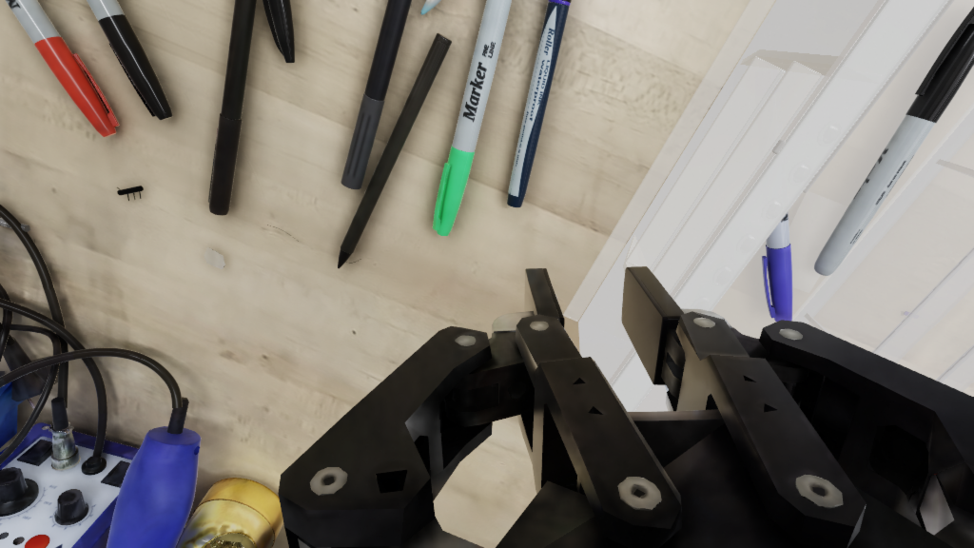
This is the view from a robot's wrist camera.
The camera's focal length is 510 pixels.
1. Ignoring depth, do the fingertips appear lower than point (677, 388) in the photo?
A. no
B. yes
A. no
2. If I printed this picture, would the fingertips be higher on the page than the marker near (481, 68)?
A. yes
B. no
B. no
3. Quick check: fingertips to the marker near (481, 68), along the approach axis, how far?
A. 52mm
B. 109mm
B. 109mm
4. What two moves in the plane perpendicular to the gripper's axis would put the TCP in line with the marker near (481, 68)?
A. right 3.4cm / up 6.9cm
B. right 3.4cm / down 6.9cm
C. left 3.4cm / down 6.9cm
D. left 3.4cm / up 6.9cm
D. left 3.4cm / up 6.9cm
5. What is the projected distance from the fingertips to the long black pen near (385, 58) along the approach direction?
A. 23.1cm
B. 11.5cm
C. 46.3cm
B. 11.5cm
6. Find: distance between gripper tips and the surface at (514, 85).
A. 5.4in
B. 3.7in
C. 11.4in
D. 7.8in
A. 5.4in
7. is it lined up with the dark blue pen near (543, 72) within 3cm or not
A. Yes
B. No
B. No
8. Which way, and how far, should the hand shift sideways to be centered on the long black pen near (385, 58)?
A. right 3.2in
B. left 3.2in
B. left 3.2in
